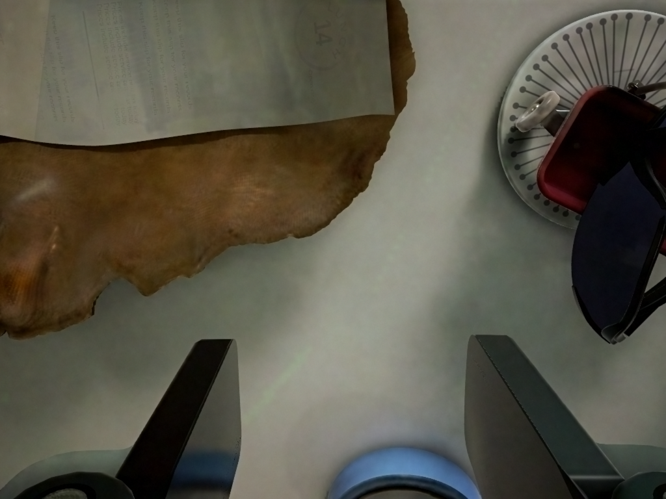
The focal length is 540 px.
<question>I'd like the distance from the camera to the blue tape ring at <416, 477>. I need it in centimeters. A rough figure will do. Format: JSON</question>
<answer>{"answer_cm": 30}</answer>
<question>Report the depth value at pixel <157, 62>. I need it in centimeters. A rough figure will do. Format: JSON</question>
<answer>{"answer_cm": 26}</answer>
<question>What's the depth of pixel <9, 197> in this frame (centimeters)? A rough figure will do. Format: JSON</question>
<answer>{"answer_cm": 27}</answer>
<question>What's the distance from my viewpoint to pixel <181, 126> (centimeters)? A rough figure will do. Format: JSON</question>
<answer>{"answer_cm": 27}</answer>
